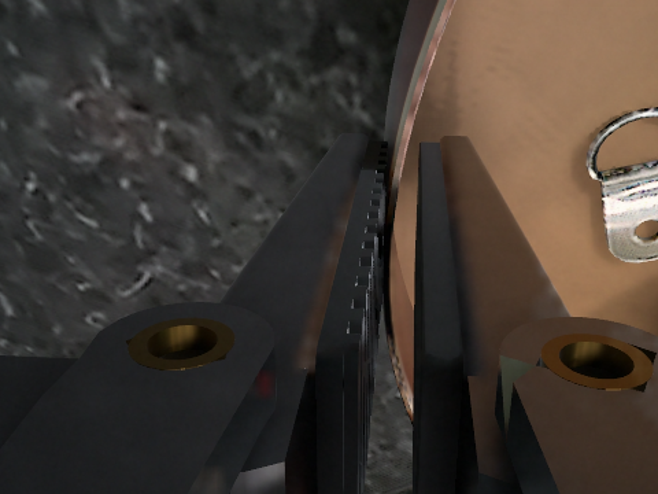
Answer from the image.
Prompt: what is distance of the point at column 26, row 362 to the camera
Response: approx. 2.0 inches

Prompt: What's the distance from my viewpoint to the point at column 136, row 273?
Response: approx. 7.2 inches

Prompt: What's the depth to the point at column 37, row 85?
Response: approx. 6.1 inches

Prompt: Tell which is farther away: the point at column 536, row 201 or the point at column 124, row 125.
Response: the point at column 124, row 125

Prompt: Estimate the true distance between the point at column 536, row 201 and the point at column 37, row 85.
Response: approx. 4.0 inches

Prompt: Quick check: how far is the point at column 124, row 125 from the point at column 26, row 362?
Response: approx. 4.5 inches

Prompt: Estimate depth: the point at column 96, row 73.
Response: approx. 6.0 inches

